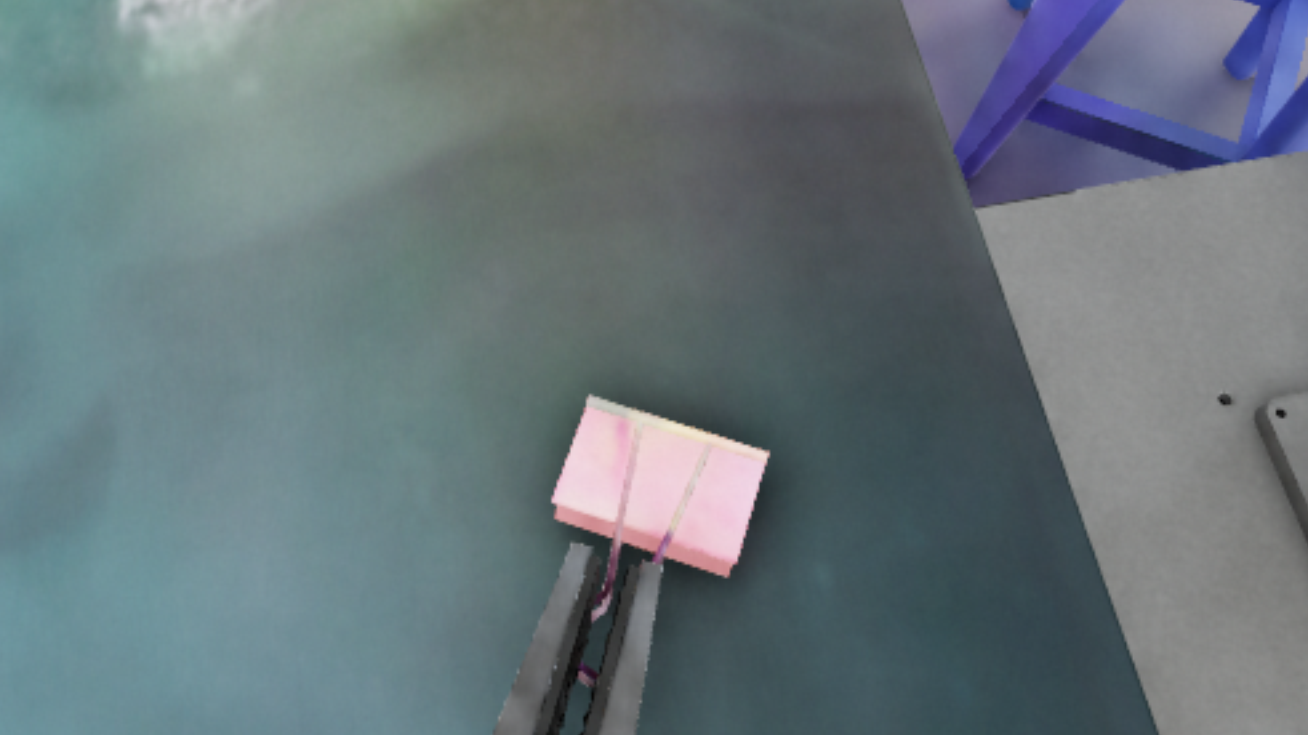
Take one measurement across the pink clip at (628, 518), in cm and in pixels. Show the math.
Real span ~ 4.2 cm
Edge pixels: (554, 495), (737, 553)
Span in the image = sqrt((737 - 554)**2 + (553 - 495)**2) = 192 px
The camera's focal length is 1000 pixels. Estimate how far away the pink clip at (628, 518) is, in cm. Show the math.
Distance = focal length * real span / span in the image = 1000 * 4.2 / 192 = 21.9 cm
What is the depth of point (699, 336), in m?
0.256
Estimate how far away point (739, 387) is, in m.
0.250
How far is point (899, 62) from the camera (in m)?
0.284
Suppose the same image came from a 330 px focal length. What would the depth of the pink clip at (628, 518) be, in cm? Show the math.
Distance = focal length * real span / span in the image = 330 * 4.2 / 192 = 7.2 cm
